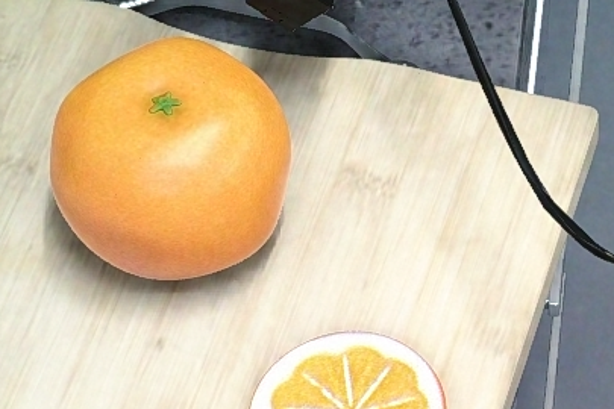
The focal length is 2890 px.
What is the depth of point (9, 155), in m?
0.902
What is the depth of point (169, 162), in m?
0.833
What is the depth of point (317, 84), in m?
0.915
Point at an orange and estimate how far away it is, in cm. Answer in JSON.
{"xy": [193, 164], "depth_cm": 83.3}
